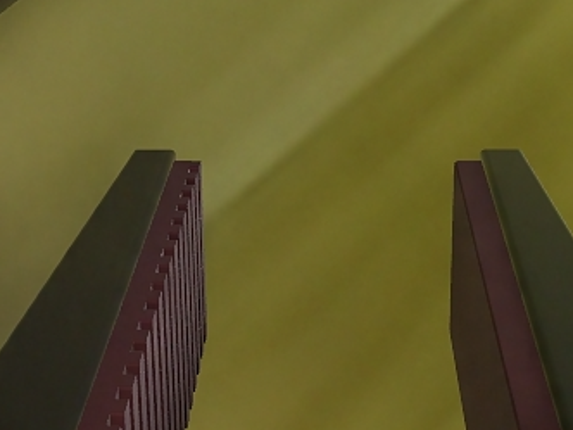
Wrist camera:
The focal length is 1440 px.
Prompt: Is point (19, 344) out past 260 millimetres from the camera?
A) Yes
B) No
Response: B

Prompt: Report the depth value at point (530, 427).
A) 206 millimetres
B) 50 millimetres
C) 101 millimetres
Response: C

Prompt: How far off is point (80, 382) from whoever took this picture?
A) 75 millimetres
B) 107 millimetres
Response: B

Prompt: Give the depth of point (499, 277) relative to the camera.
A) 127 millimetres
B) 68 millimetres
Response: A

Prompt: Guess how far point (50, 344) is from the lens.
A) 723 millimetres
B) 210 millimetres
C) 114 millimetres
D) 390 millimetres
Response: C

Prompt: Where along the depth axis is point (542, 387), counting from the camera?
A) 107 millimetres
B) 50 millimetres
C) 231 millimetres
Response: A

